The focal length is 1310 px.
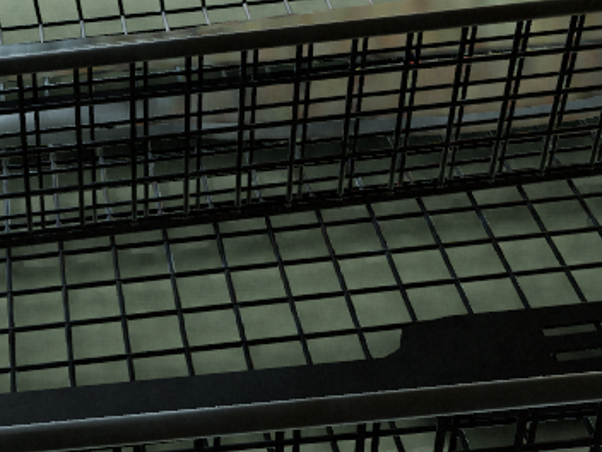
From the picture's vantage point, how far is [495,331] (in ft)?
0.722

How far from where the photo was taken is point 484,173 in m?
0.255

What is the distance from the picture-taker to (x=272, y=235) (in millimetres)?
240

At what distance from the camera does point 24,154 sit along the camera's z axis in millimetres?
226

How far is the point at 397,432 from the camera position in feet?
0.532

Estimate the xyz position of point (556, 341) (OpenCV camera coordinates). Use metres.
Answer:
(0.041, 0.018, 0.218)

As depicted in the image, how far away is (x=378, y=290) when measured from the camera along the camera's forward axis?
22.9 cm

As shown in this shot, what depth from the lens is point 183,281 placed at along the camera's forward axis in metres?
0.236

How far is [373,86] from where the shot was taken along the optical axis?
27.0 cm

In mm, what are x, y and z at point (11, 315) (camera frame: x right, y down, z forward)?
(-50, 16, 223)

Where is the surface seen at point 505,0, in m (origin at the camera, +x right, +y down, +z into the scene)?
(0.045, -0.050, 0.295)

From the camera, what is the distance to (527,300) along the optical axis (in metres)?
0.228
